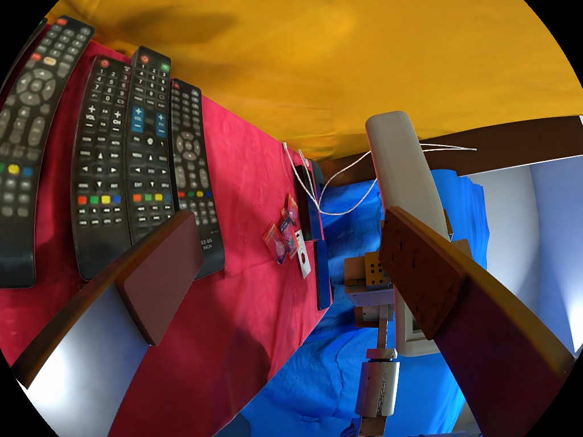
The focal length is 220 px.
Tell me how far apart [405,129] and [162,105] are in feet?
0.73

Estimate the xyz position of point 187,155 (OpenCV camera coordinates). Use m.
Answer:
(-0.100, -0.060, 0.189)

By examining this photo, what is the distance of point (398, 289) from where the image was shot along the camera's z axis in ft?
0.20

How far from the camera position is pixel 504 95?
30.2 cm

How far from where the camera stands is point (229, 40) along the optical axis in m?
0.18

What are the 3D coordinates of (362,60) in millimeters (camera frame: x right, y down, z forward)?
(102, -227, 246)

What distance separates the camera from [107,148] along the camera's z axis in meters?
0.11

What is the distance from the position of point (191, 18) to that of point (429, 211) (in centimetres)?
27.9

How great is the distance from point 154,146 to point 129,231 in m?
0.07

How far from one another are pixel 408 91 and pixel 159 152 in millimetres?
420

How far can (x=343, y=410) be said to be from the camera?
2.232ft

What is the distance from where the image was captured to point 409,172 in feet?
0.52

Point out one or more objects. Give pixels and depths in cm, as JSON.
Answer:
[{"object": "orange battery pack", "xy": [288, 229], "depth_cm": 38.1}, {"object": "white battery card", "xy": [300, 242], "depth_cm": 43.3}, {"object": "black phone", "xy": [320, 258], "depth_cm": 50.9}, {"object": "black remote", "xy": [99, 192], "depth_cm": 10.5}]

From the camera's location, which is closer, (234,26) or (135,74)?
(135,74)

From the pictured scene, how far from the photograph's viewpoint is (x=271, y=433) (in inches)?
36.67

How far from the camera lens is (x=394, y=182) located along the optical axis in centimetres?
16.1

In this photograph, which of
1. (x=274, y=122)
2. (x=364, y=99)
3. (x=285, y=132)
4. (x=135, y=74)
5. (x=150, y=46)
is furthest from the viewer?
(x=285, y=132)

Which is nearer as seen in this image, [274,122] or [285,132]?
[274,122]
